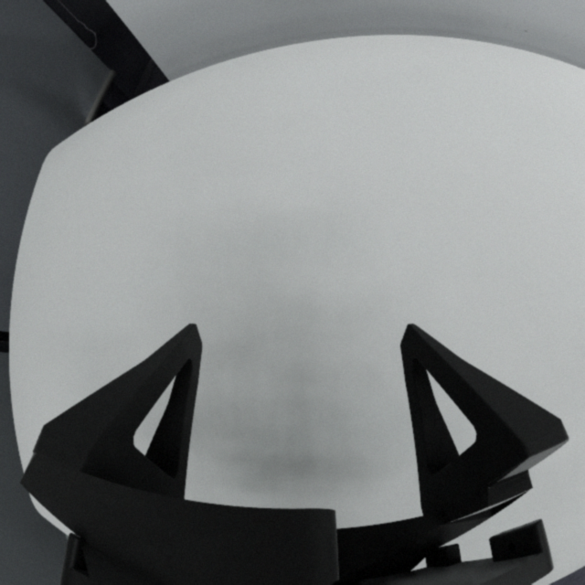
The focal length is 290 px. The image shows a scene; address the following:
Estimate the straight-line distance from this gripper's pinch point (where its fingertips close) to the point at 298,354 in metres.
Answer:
0.105

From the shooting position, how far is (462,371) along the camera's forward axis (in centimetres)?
7.5

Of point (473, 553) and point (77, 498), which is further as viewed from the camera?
point (473, 553)

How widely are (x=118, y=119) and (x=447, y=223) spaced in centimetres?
48.0

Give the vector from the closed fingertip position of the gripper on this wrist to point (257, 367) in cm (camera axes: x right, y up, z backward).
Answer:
(-3.3, -4.3, -10.5)

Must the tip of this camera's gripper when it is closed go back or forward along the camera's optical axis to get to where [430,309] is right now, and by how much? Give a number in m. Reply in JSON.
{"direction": "forward", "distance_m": 0.084}

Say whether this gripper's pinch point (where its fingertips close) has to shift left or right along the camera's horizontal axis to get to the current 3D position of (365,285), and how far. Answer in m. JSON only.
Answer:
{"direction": "right", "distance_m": 0.052}

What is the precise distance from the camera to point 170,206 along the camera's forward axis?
0.273m

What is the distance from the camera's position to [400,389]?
0.197 metres

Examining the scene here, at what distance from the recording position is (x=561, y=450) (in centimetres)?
14.8

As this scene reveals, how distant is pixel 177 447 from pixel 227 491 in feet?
0.559

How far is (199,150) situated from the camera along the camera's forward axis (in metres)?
0.279

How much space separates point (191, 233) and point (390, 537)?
27.0cm

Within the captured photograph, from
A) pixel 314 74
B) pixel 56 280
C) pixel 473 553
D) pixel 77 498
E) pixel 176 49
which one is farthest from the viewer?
pixel 176 49

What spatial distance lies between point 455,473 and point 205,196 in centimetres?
28.4

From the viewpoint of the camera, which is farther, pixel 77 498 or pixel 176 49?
pixel 176 49

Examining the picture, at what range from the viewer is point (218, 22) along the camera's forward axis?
473 millimetres

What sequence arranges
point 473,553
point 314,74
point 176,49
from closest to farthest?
point 473,553 < point 314,74 < point 176,49

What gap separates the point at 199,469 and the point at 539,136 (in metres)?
0.491

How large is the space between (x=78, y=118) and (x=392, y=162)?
1.468m

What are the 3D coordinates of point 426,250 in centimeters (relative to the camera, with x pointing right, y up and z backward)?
(10.7, 3.3, -21.0)

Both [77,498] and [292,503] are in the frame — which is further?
[292,503]

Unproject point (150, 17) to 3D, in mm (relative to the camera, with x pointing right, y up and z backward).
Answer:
(-352, 679, -408)

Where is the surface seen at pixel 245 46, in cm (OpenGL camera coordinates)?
(-12.7, 66.6, -56.4)

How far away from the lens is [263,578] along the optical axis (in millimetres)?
29

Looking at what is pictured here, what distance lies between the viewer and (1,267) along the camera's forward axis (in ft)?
2.033

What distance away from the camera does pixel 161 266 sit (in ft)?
0.858
